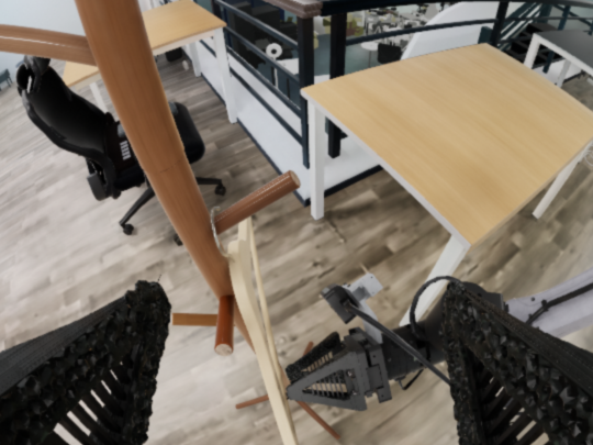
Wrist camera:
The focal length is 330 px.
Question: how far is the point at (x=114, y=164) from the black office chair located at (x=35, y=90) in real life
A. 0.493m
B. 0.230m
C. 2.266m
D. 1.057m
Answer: A. 0.493m

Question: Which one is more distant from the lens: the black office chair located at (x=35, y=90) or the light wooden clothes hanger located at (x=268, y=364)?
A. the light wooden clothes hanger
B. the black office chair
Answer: B. the black office chair

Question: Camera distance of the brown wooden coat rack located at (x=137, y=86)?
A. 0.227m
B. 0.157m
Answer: B. 0.157m

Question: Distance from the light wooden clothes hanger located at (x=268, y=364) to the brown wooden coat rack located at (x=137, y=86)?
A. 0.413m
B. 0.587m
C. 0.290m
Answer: C. 0.290m

